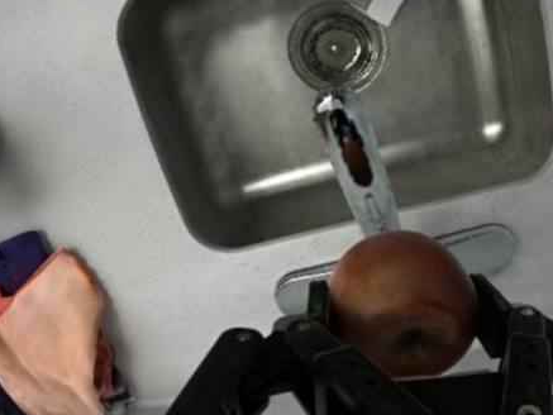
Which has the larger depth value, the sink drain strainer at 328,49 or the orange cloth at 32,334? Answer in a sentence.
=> The sink drain strainer is the more distant one.
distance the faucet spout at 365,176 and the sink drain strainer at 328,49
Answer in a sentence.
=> I'd say 333 mm.
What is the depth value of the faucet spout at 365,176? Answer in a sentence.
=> The depth is 186 mm.
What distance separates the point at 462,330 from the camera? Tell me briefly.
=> Somewhere near 123 mm.
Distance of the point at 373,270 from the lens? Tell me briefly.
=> About 132 mm.
